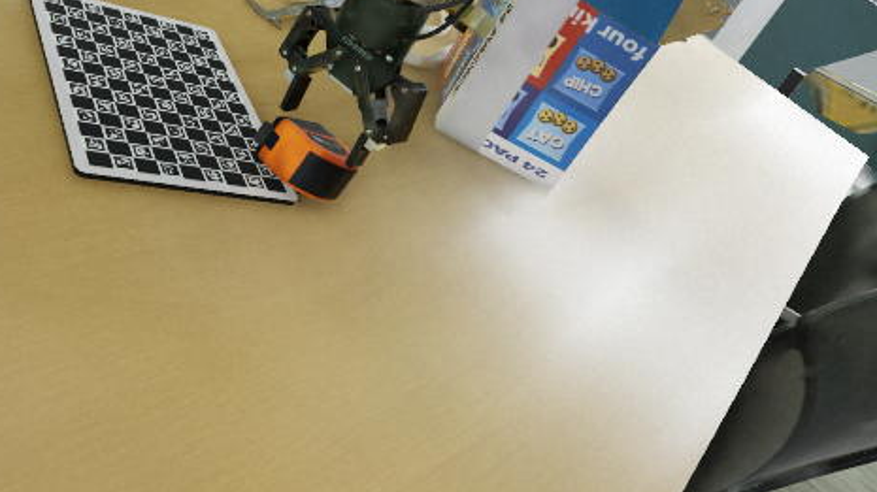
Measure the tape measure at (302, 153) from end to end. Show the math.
Actual size ≈ 9.8 cm
Endpoints: (265, 120), (344, 190)
Size in the image = √((344 - 265)² + (190 - 120)²) = 106 px
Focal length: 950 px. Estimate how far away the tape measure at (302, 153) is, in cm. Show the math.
Distance = focal length · actual size / size in the image = 950 · 9.8 / 106 = 87.8 cm
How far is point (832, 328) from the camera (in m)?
1.233
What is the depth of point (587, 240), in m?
1.126
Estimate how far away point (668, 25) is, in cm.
108.3
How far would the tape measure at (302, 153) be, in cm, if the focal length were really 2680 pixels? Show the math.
Distance = focal length · actual size / size in the image = 2680 · 9.8 / 106 = 247.8 cm
